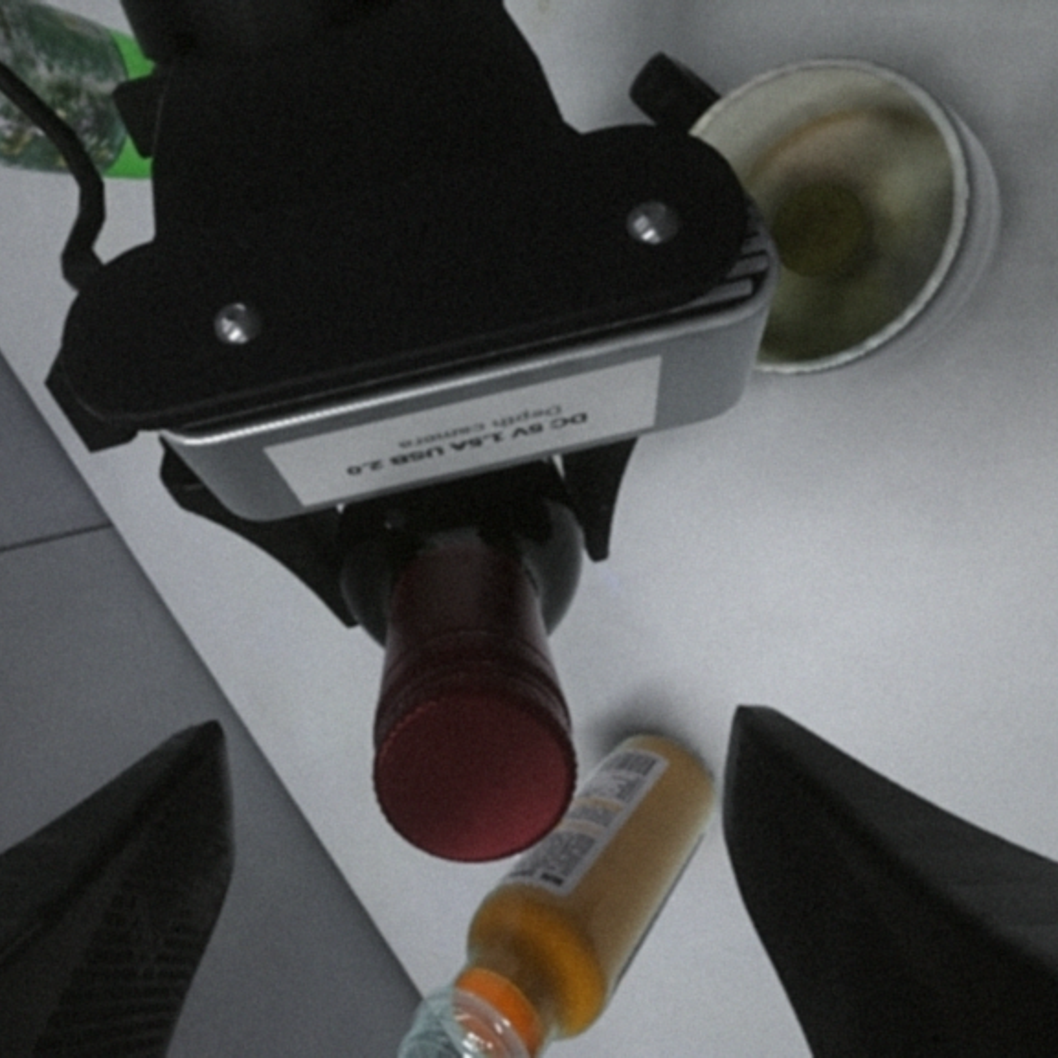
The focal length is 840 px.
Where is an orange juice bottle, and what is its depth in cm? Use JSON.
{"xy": [517, 985], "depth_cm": 26.0}
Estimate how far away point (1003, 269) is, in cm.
28.0
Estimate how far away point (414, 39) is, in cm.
11.3
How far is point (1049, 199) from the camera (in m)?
0.270
